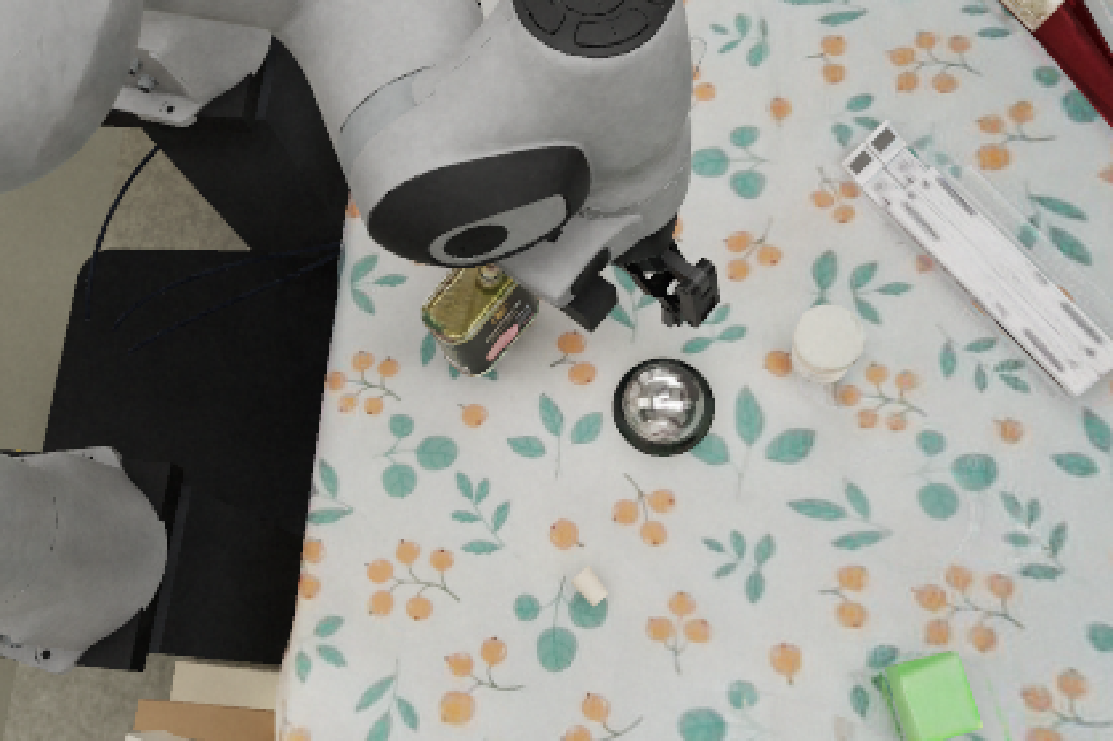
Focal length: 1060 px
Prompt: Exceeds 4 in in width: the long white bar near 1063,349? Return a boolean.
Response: false

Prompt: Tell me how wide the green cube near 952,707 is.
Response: 2.2 in or so.

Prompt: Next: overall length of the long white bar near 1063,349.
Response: 10.8 in, roughly.

